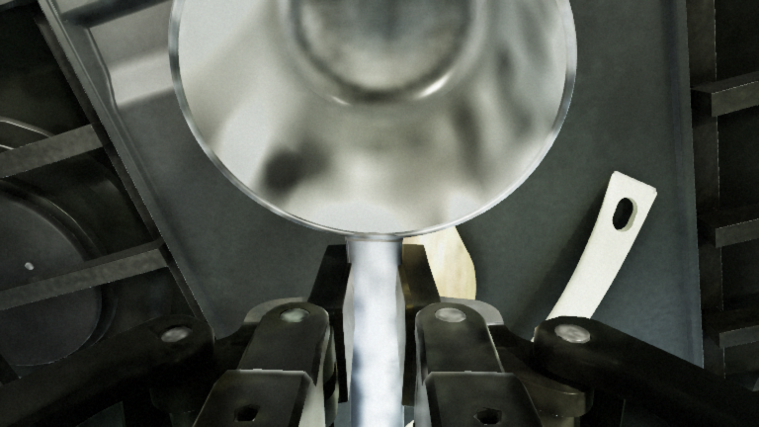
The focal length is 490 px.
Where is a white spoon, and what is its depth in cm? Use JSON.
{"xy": [579, 295], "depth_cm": 21.3}
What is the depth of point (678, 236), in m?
0.221
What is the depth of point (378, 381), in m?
0.140
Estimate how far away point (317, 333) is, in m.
0.076
